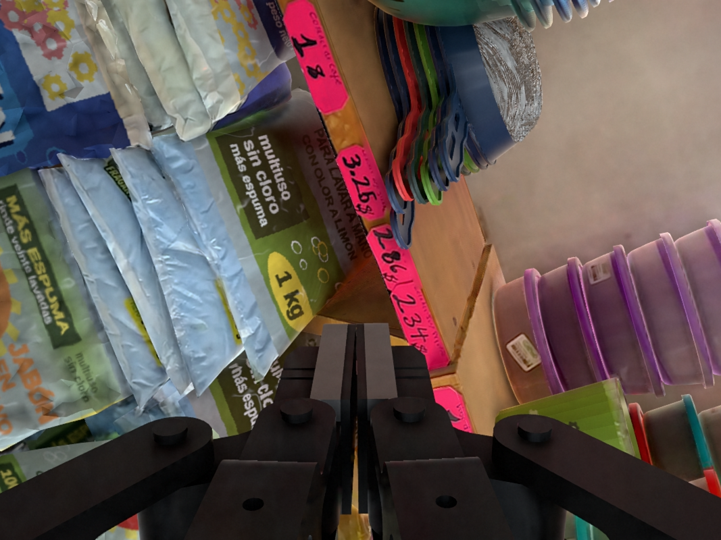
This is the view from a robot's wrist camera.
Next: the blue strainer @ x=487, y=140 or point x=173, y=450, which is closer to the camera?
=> Point x=173, y=450
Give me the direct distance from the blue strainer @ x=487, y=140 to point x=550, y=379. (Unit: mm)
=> 197 mm
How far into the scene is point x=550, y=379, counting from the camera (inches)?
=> 23.6 in
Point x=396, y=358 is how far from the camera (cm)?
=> 14.9 cm
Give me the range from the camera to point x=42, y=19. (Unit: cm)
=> 48.3 cm
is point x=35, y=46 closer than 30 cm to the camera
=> No
